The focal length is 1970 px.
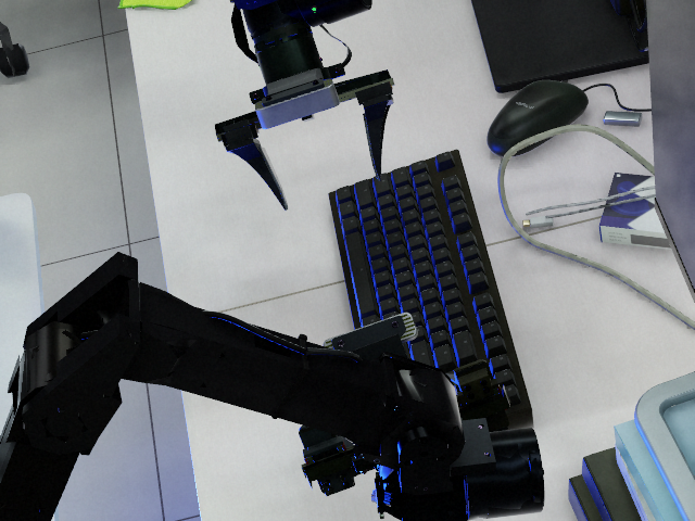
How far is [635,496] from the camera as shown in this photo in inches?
59.44

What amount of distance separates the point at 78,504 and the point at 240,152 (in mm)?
1059

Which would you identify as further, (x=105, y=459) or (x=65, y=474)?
(x=105, y=459)

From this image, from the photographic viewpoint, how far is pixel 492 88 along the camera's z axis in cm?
202.3

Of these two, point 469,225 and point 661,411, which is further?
point 469,225

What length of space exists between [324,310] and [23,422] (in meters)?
0.534

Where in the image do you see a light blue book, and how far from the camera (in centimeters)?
(648,481), 147.9 centimeters

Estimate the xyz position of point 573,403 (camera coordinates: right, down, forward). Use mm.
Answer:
(193, 122, 1677)

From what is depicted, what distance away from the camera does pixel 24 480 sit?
1.370 m

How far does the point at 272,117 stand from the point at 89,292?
17.48 inches

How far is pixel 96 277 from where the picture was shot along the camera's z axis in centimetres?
133.6

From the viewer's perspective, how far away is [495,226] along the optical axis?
1.864m

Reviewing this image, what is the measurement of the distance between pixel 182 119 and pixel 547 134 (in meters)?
0.455

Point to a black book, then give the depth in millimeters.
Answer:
[582, 508], 1558 millimeters

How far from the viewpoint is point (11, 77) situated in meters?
3.538

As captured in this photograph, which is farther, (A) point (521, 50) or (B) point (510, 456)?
(A) point (521, 50)

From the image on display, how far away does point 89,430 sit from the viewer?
1321 mm

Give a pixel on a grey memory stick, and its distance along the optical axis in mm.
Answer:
[634, 122], 1930 mm

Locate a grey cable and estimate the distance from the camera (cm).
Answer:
(622, 278), 177.0 cm

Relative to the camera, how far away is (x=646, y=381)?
1.680 m

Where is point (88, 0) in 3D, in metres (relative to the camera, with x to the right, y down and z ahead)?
(-0.485, -0.487, 3.688)
